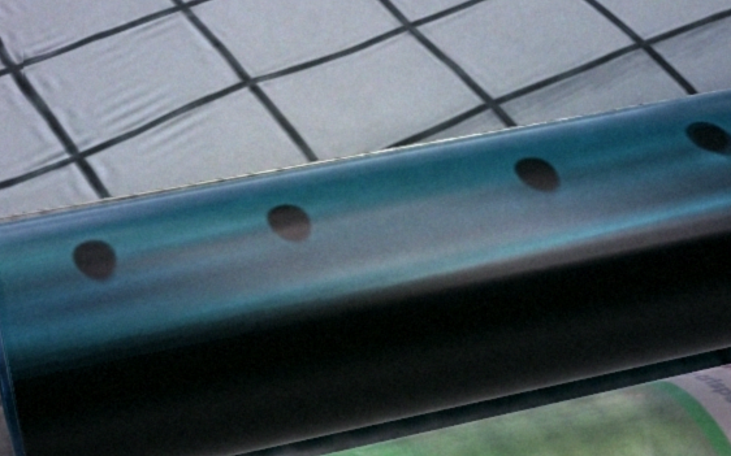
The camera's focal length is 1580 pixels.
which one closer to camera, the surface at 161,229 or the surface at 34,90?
surface at 161,229
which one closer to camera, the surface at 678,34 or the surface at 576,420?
surface at 576,420
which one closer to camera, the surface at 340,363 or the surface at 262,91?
surface at 340,363
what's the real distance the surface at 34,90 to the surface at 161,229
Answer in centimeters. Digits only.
11.6
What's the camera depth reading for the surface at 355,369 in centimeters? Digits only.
29.5
